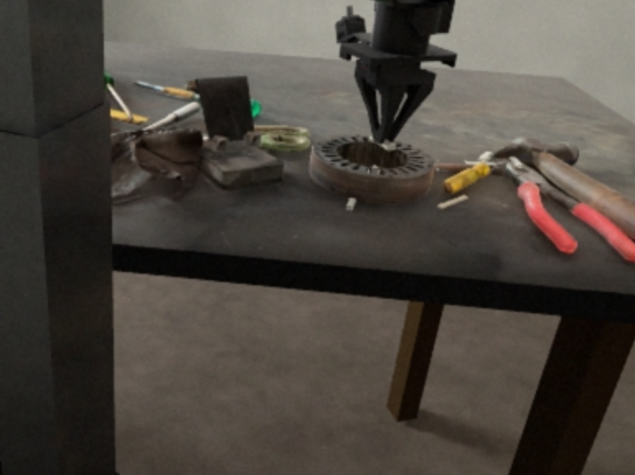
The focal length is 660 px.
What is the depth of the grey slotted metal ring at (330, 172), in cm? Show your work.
Physical span ≈ 12.6 cm
Edges: (310, 159), (431, 179)
Span in pixels = sqrt((431 - 310)^2 + (179 - 159)^2) = 123 px
Distance from the camera = focal length * physical span / span in pixels = 660 * 12.6 / 123 = 67.6 cm
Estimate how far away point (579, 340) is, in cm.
66.6
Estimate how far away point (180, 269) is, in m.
0.570
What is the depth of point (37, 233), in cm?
35.3
